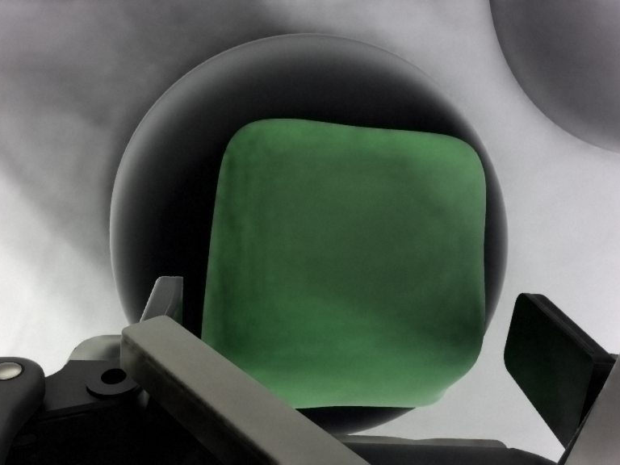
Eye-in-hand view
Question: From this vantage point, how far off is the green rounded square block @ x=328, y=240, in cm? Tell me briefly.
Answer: 16.8 cm or so.

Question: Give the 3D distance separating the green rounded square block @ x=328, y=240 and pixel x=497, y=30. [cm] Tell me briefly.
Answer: It comes to 13.8 cm.

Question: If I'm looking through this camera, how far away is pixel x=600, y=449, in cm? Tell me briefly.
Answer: 8.6 cm.

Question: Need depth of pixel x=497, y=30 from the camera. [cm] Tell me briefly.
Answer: Maybe 25.3 cm.

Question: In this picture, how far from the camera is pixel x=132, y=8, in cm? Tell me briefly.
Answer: It's roughly 23.9 cm from the lens.

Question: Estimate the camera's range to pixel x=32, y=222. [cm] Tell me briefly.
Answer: Looks like 26.4 cm.

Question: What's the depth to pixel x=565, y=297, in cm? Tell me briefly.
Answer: Maybe 30.1 cm.

